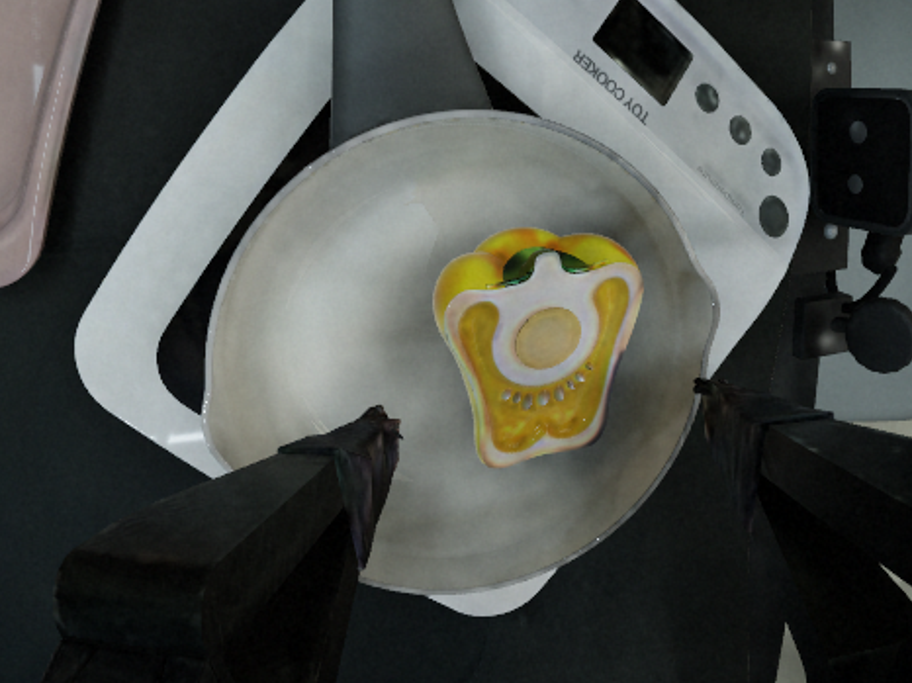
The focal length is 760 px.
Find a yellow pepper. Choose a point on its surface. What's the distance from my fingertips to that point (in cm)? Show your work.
Where the fingertips would meet: pixel (546, 410), depth ≈ 14.6 cm
Yellow pepper: pixel (521, 302), depth ≈ 16.3 cm
Forward = object depth - fingertip depth = 16.3 - 14.6 = 1.7 cm
Right of the fingertips ≈ -0.6 cm
Down from the fingertips ≈ -2.1 cm
Total distance = sqrt(forward^2 + right^2 + down^2) = sqrt(1.7^2 + (-0.6)^2 + (-2.1)^2) = 2.8 cm
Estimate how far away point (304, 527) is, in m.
0.098
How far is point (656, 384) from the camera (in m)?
0.192
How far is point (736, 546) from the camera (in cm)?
28.1
